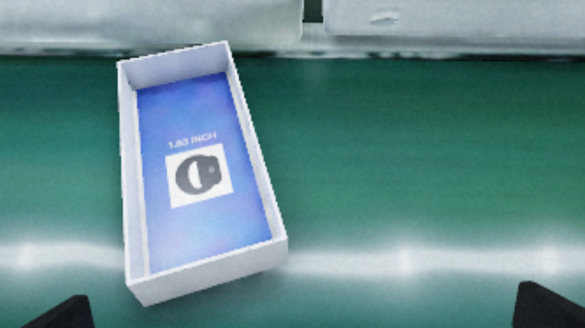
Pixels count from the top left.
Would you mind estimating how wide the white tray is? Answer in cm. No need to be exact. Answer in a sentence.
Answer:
That'd be about 7 centimetres.
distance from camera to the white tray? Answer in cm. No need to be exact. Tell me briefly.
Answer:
29 centimetres or so.
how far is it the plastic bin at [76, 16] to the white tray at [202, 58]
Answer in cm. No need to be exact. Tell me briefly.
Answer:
About 10 centimetres apart.
